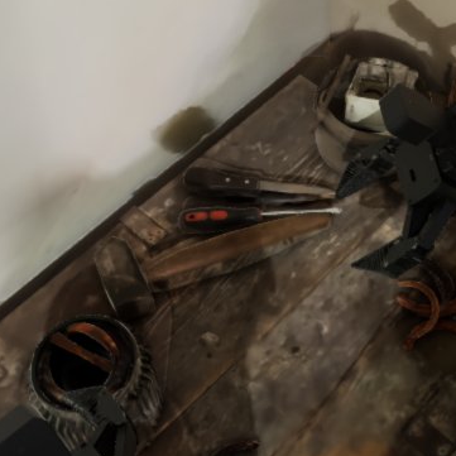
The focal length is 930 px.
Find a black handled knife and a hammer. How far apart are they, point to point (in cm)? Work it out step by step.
Black handled knife: pixel (202, 181), depth ≈ 124.7 cm
Hammer: pixel (248, 252), depth ≈ 117.9 cm
Gap in the image plane ≈ 10.7 cm
Depth gap = 124.7 - 117.9 = 6.8 cm
Total distance = √(gap in the image plane² + depth gap²) = √(10.7² + 6.8²) = 12.7 cm
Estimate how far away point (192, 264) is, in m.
1.174
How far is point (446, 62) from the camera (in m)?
1.347
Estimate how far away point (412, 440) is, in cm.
104.4
